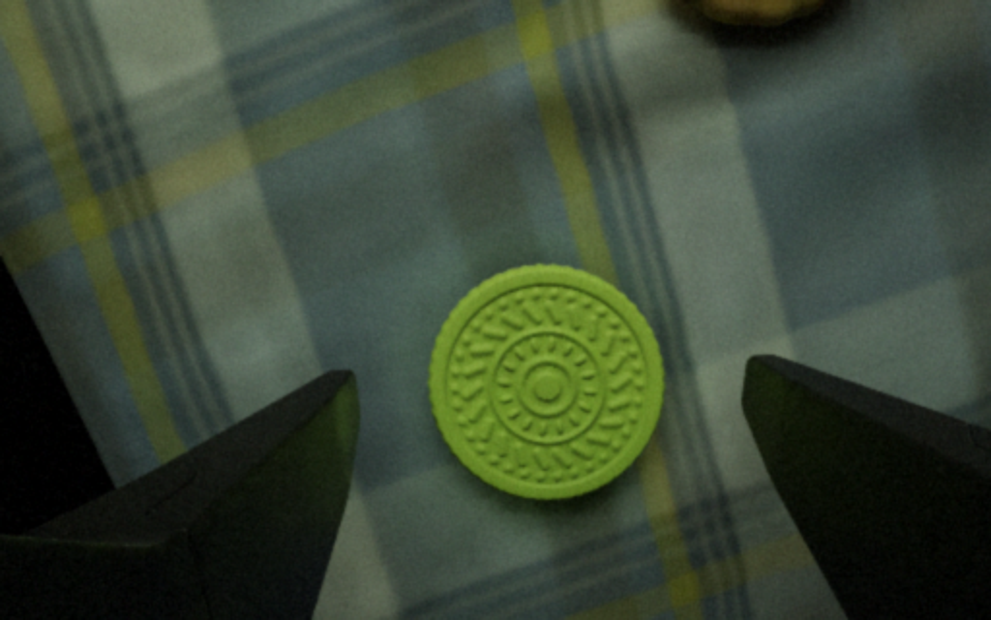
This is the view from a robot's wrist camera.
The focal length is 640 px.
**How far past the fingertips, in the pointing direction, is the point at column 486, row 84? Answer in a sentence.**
The approach depth from the fingertips to the point at column 486, row 84 is about 29 mm.

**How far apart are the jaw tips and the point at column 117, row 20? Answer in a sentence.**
The point at column 117, row 20 sits 103 mm from the gripper's fingertips.

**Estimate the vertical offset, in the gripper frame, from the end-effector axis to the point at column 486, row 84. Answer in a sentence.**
The TCP, moving up or down in the end effector's frame to center on the point at column 486, row 84, needs to go 49 mm up.

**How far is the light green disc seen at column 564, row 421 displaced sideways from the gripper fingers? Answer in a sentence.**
The side offset from the fingertips to the light green disc seen at column 564, row 421 works out to 3 mm right.

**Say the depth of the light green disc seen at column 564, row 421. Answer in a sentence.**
In this image, the depth of the light green disc seen at column 564, row 421 is roughly 119 mm.

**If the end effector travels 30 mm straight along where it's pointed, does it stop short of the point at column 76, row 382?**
No.

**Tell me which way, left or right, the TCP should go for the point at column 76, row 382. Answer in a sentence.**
For alignment with the point at column 76, row 382, the direction of travel is left.

